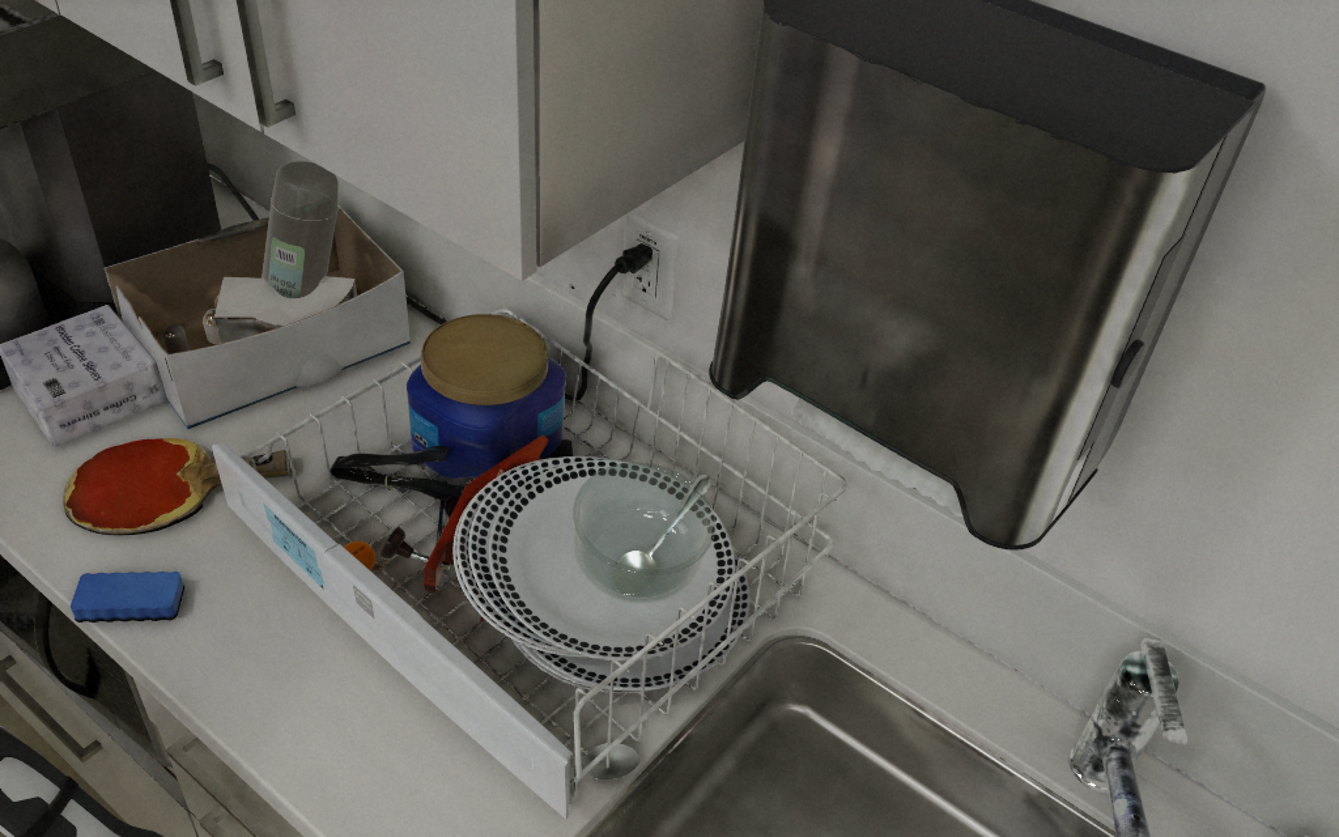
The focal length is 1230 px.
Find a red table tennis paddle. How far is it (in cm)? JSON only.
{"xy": [119, 502], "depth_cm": 143.9}
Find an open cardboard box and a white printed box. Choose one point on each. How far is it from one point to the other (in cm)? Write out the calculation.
Open cardboard box: pixel (349, 318), depth: about 158.8 cm
White printed box: pixel (103, 390), depth: about 151.1 cm
Difference in the image plane: about 29.7 cm
Depth difference = 158.8 - 151.1 = 7.7 cm
Total distance = sqrt(difference in the image plane^2 + depth difference^2) = sqrt(29.7^2 + 7.7^2) = 30.7 cm
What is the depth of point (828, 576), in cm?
144.6
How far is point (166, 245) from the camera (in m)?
1.671
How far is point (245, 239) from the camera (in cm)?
167.9
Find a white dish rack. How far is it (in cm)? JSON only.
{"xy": [326, 568], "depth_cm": 126.3}
